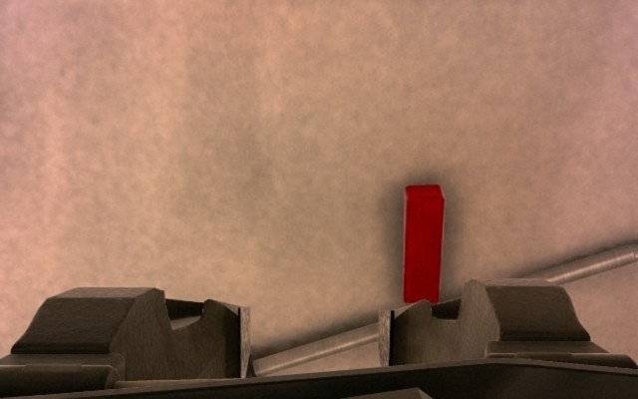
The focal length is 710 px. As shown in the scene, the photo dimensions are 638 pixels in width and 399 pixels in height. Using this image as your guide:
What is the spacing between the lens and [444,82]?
0.697 feet

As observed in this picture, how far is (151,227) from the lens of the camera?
0.767 ft

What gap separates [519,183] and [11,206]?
0.17m

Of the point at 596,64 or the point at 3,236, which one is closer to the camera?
the point at 596,64

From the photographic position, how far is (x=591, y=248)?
232 mm

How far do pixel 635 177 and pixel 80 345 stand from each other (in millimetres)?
182

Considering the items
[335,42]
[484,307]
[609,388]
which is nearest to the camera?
[609,388]

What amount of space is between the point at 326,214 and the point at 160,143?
2.25 inches

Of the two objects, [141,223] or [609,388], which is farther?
[141,223]

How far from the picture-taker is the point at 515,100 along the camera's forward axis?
214mm

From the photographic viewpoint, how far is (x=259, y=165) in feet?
0.73

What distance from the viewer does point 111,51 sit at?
211 mm

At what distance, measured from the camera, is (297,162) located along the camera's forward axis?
0.22 meters

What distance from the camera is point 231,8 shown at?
8.10 inches

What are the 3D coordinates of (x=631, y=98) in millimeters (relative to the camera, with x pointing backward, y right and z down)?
(-213, 94, -30)

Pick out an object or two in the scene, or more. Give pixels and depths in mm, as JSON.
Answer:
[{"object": "rod", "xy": [355, 337], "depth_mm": 239}]

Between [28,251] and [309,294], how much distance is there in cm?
9.6

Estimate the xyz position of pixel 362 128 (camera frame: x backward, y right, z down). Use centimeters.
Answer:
(-21.9, 1.3, -2.2)
